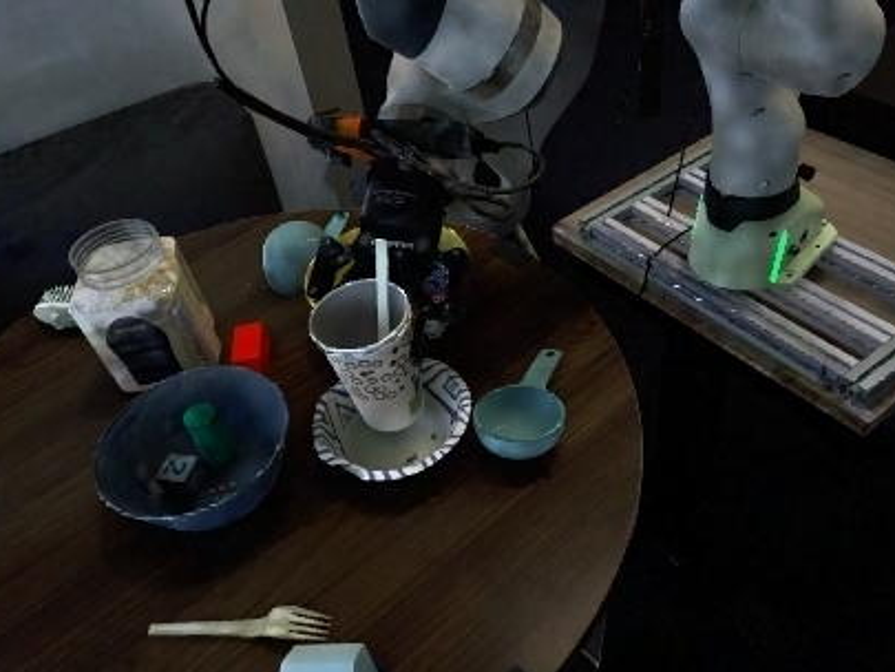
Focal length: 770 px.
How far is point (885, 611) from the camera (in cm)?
166.6
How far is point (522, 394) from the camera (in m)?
0.717
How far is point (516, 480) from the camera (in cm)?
68.0
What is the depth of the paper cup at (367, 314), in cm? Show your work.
Physical span ≈ 8.8 cm
Endpoints: (309, 334), (408, 301)
Apparent span = √((408 - 309)² + (334 - 301)²) = 104 px
Depth = focal length × physical span / apparent span = 770 × 8.8 / 104 = 65.2 cm
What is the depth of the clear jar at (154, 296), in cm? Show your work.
Physical span ≈ 12.4 cm
Endpoints: (84, 332), (192, 278)
Apparent span = √((192 - 84)² + (332 - 278)²) = 121 px
Depth = focal length × physical span / apparent span = 770 × 12.4 / 121 = 78.9 cm
